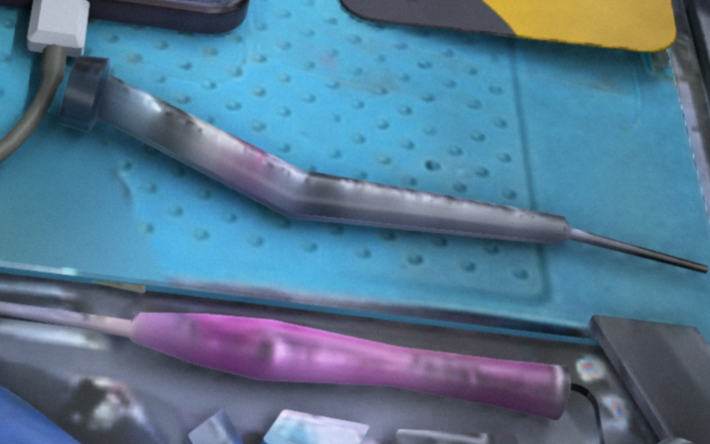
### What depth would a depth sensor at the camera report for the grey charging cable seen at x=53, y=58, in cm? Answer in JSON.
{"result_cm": 30.9}

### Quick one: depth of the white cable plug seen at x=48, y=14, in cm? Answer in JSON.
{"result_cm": 31.5}

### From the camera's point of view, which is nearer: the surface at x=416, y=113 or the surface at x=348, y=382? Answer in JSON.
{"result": "surface at x=348, y=382"}

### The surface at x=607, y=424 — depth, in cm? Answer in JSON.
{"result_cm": 28.8}

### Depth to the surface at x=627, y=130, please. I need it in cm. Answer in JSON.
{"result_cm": 33.9}

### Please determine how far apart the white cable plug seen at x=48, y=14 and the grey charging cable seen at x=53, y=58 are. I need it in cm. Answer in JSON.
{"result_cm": 1.1}

